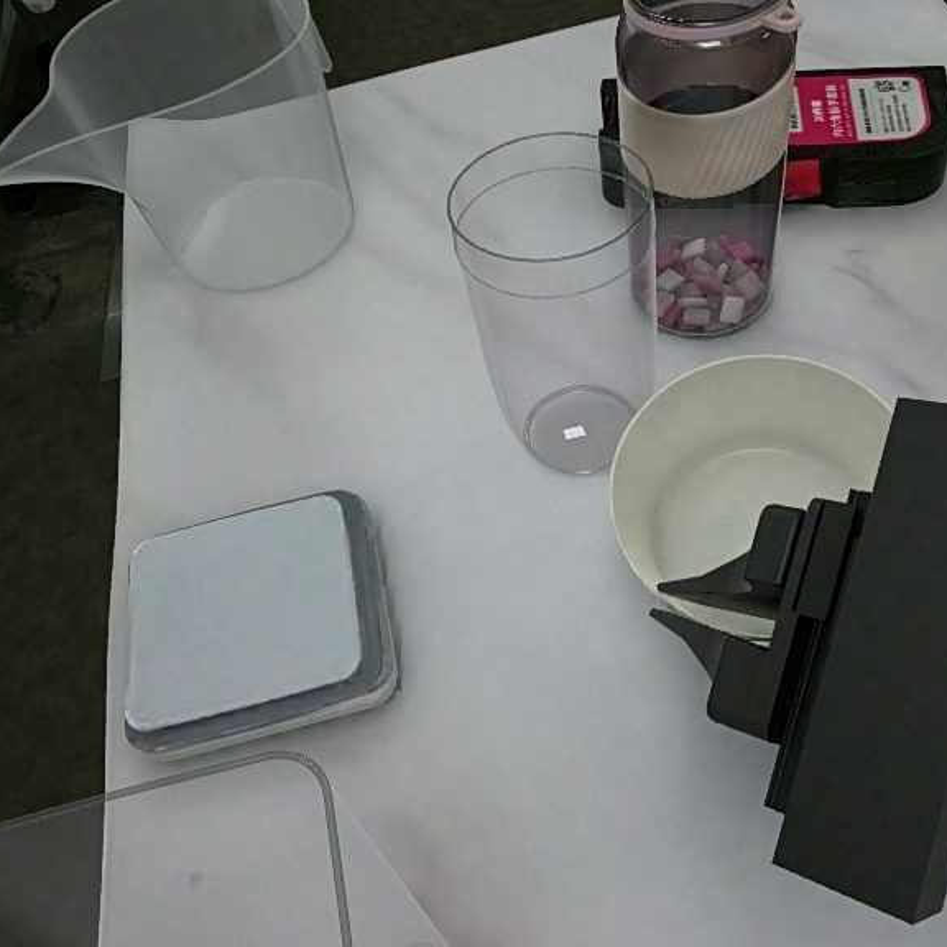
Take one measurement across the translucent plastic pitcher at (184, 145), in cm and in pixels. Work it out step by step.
Physical size ≈ 18.4 cm
Endpoints: (0, 145), (340, 145)
Apparent size = 340 − 0 = 340 px
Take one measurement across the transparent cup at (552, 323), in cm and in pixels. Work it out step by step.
Physical size ≈ 15.8 cm
Endpoints: (550, 133), (555, 471)
Apparent size = √((555 − 550)² + (471 − 133)²) = 338 px
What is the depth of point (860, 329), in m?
0.535
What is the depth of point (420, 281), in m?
0.605
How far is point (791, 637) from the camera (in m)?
0.232
